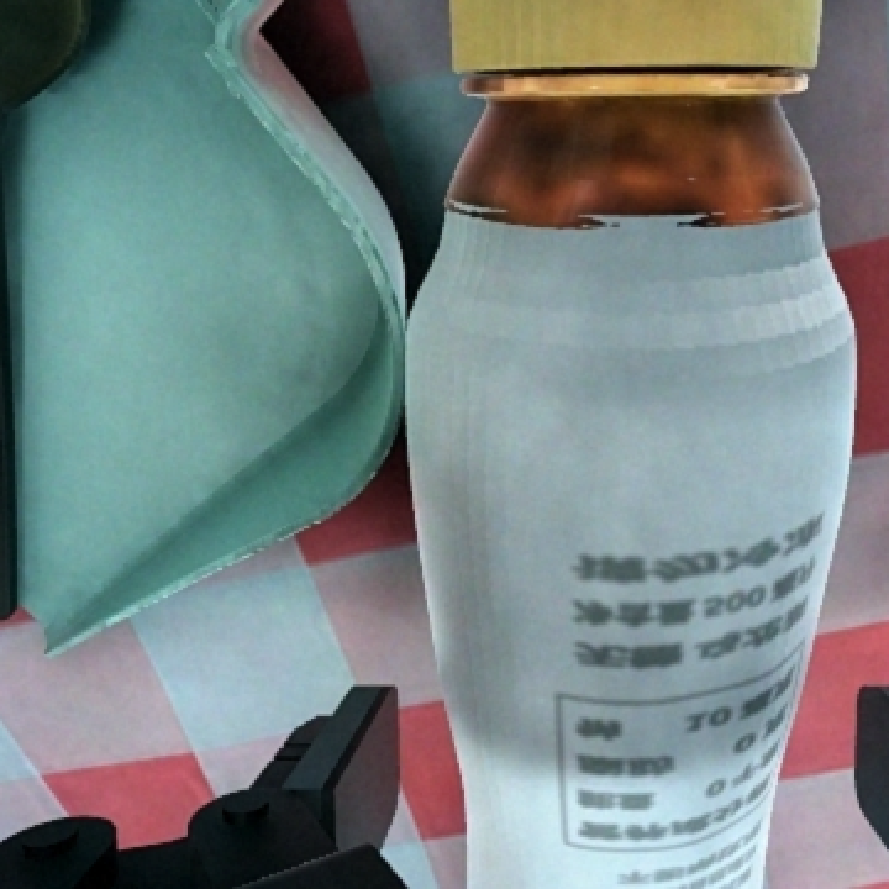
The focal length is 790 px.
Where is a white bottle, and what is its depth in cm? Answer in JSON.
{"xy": [556, 361], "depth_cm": 8.2}
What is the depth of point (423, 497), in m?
0.102
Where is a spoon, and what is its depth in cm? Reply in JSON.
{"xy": [1, 53], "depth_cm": 11.8}
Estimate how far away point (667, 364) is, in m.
0.080
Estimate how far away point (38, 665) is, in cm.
16.8
